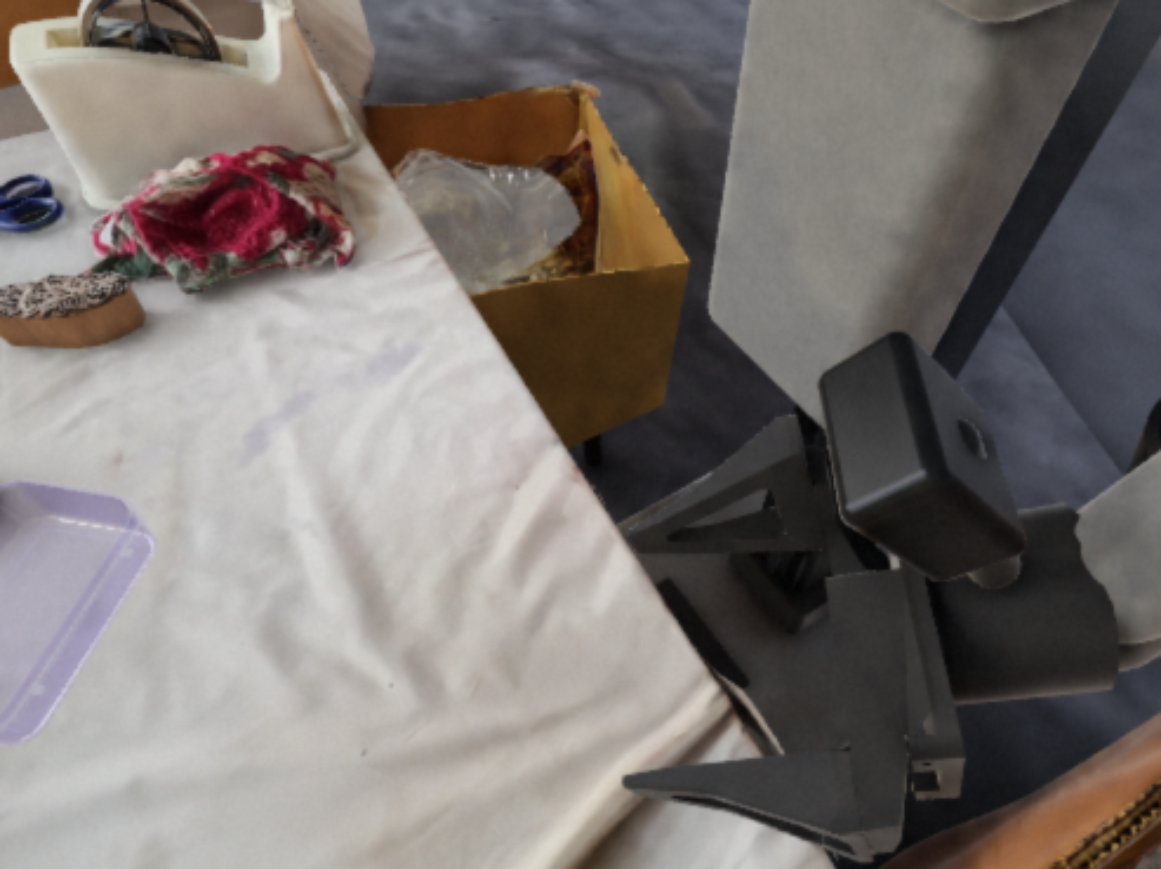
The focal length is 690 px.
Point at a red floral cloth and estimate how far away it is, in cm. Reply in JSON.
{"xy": [198, 243], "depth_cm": 51.6}
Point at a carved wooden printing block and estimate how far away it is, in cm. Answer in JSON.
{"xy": [41, 316], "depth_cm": 45.7}
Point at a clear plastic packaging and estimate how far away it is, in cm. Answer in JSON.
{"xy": [474, 198], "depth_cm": 93.1}
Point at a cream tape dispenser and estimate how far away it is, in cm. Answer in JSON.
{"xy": [255, 97], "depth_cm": 55.3}
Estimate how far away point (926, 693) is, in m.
0.18
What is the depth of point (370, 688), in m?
0.36
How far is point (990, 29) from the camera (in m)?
0.29
